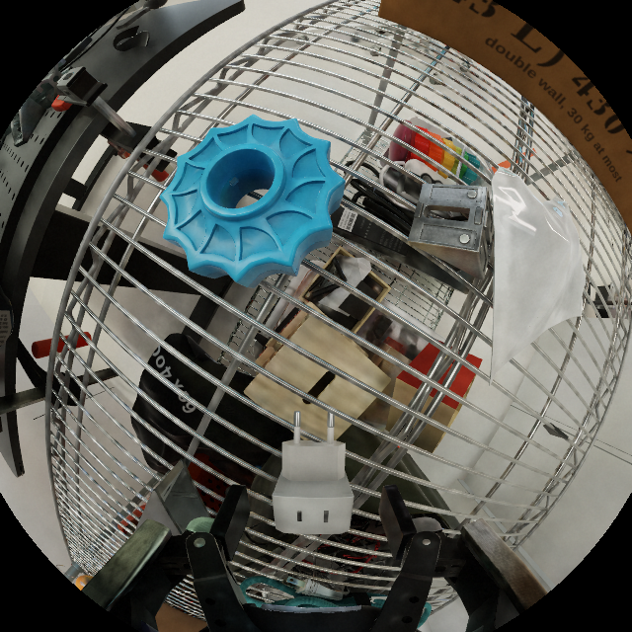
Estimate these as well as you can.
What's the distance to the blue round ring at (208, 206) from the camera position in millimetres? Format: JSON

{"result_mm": 84}

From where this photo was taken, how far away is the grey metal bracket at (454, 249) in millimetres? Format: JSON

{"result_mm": 104}

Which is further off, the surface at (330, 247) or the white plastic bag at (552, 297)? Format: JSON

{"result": "surface at (330, 247)"}

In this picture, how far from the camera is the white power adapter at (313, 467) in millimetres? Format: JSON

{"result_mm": 115}

